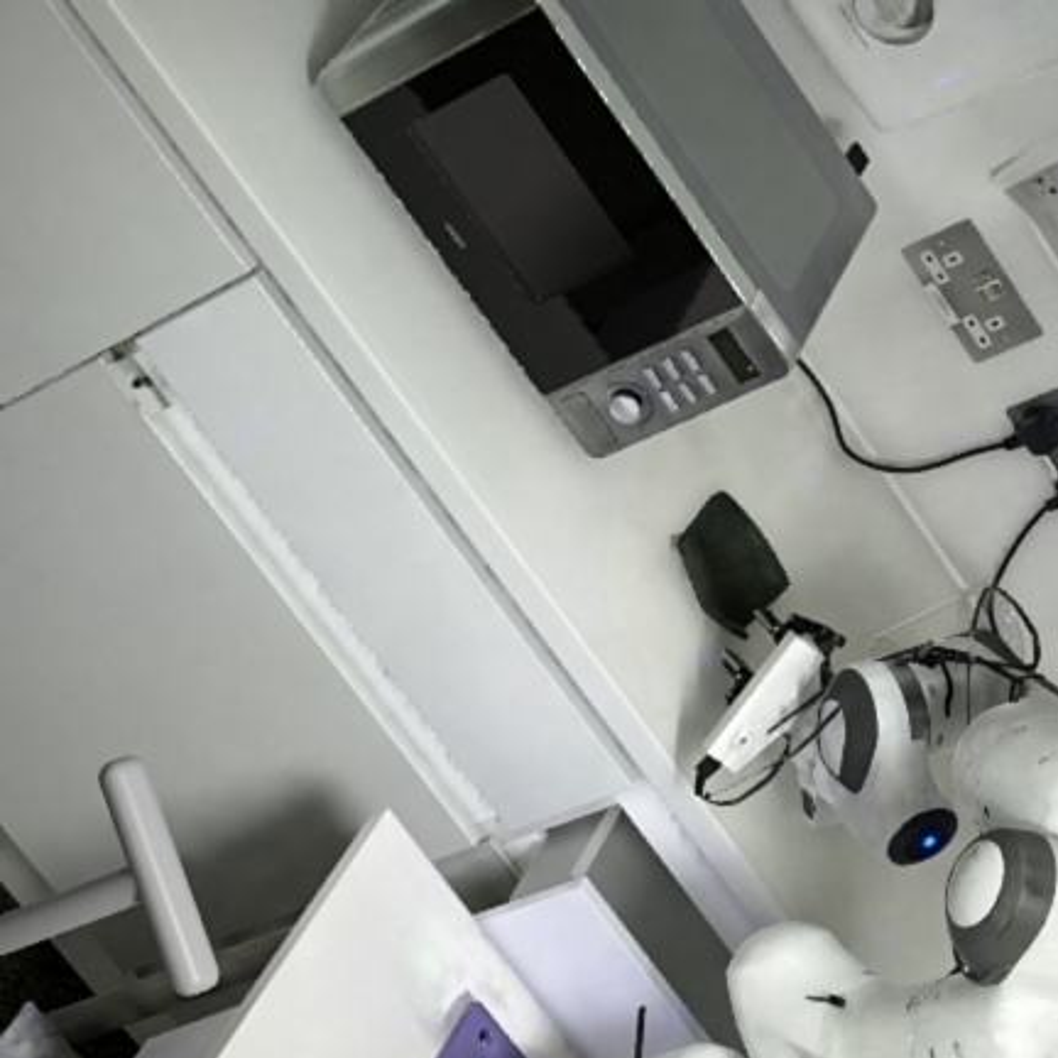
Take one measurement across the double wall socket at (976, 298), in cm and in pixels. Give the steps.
Actual size ≈ 14.6 cm
Edges: (934, 233), (1010, 350)
Apparent size = √((1010 - 934)² + (350 - 233)²) = 140 px
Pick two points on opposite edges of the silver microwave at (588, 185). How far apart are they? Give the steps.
Actual size ≈ 37.0 cm
Edges: (457, 281), (773, 51)
Apparent size = √((773 - 457)² + (281 - 51)²) = 391 px
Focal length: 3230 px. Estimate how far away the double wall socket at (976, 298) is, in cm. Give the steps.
Distance from the camera = focal length · actual size / apparent size = 3230 · 14.6 / 140 = 336.8 cm
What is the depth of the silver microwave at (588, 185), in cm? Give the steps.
Distance from the camera = focal length · actual size / apparent size = 3230 · 37.0 / 391 = 305.7 cm
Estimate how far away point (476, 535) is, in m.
2.897
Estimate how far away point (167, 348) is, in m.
2.904
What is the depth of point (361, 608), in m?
3.005
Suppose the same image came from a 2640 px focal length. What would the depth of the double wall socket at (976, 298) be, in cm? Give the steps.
Distance from the camera = focal length · actual size / apparent size = 2640 · 14.6 / 140 = 275.3 cm
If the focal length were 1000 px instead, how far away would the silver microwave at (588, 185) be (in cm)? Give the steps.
Distance from the camera = focal length · actual size / apparent size = 1000 · 37.0 / 391 = 94.6 cm
